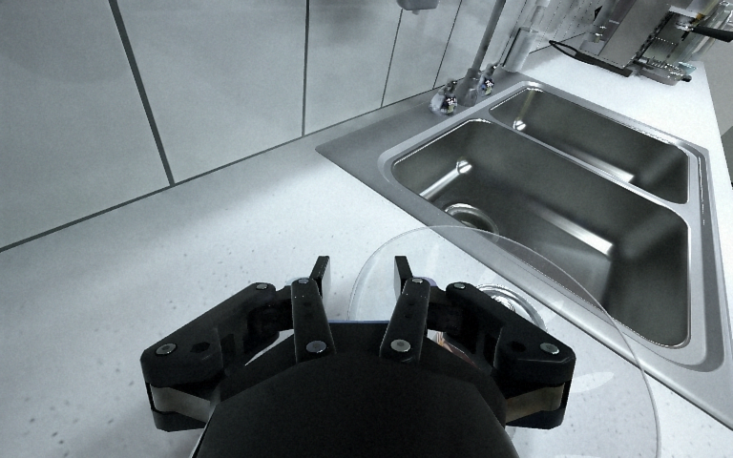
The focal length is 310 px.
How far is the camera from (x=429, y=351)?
10.4 cm

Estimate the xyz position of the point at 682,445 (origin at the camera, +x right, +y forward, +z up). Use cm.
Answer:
(26.8, 26.5, -18.3)

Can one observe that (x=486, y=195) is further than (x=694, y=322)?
Yes

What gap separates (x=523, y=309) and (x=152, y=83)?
0.37m

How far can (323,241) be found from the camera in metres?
0.35

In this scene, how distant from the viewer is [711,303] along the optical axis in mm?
394

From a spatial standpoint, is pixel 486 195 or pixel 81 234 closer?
pixel 81 234

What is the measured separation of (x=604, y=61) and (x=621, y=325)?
4.404ft

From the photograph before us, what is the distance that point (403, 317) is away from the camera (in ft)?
0.36

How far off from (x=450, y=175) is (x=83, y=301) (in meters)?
0.65

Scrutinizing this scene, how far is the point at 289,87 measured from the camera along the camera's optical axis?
417mm

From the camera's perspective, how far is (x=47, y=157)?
0.26 metres

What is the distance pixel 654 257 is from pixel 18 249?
2.803 ft

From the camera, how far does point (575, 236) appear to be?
64.9cm

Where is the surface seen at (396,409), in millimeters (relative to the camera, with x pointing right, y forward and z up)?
(5, 50, -29)

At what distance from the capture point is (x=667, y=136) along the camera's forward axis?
0.80m
